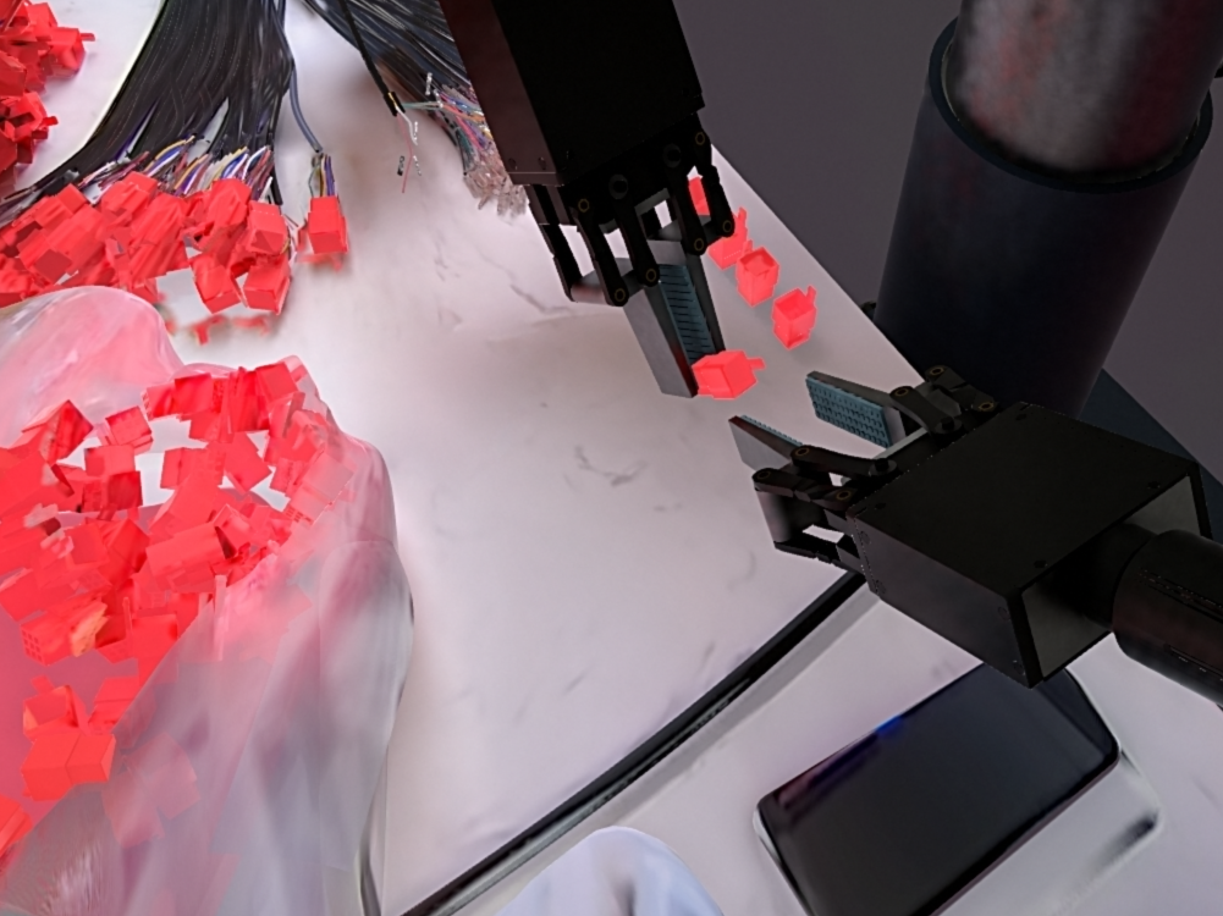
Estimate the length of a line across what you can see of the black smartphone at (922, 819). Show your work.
Physical span ≈ 16.6 cm
Opposite edges: (796, 897), (1098, 712)
Span in pixels = sqrt((1098 - 796)^2 + (897 - 712)^2) = 354 px
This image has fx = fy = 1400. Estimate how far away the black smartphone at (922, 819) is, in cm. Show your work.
Depth = focal length * physical span / span in pixels = 1400 * 16.6 / 354 = 65.6 cm
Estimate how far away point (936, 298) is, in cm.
83.5
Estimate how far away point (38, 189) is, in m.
0.794
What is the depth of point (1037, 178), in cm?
72.6
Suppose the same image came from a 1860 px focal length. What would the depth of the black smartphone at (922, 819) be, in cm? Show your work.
Depth = focal length * physical span / span in pixels = 1860 * 16.6 / 354 = 87.2 cm
